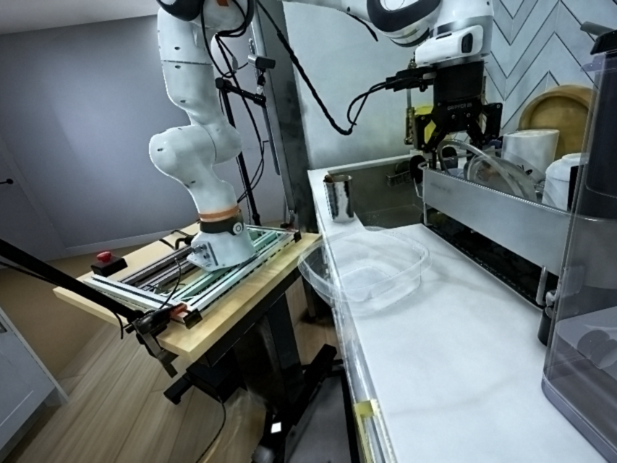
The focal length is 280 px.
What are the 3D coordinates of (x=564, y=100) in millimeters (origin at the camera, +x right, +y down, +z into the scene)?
(420, -215, 426)

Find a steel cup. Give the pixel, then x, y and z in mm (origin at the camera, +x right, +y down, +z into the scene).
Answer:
(343, 187), at (78, -96, 594)

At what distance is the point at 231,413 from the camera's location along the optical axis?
125.4 centimetres

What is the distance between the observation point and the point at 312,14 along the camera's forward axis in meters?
1.058

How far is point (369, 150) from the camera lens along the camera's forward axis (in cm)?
126.2

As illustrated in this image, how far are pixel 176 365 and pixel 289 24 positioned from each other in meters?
1.745

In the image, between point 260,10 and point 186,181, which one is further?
point 260,10

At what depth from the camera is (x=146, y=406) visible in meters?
1.372

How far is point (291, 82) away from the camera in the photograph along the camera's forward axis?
3.865 ft

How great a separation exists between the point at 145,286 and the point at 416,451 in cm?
83.6

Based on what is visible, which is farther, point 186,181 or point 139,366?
point 139,366

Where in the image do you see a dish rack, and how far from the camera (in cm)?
[515,243], 29.2 cm

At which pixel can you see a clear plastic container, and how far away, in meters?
[372,256], 0.471 meters

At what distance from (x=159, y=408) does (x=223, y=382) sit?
412 millimetres

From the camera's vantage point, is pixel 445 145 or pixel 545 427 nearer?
pixel 545 427

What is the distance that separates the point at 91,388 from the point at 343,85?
1982mm

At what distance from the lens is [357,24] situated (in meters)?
1.076

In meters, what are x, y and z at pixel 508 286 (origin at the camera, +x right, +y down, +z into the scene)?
(0.255, 0.071, 0.336)

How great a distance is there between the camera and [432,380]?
250 mm

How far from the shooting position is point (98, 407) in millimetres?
1423
